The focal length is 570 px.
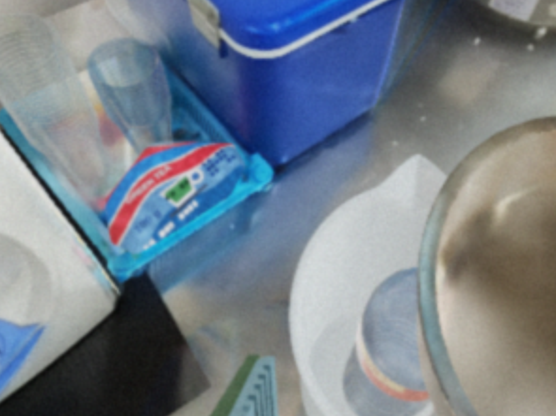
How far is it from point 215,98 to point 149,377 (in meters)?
0.314

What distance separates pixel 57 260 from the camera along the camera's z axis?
0.541 metres

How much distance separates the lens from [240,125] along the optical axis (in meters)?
0.703

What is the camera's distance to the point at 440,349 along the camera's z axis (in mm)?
192

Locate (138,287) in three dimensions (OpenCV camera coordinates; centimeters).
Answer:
(-14.1, 8.4, 70.2)

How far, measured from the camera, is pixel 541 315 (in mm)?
268

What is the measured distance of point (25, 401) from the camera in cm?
65.6

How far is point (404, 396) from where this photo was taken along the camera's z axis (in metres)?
0.448

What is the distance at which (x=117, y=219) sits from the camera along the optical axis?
663mm

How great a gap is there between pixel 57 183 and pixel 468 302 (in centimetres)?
54.8

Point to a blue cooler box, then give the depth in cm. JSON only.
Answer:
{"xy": [274, 95], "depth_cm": 60.6}

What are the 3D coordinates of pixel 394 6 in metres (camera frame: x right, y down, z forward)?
(0.126, -0.217, 0.584)

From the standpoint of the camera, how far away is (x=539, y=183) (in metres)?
0.269
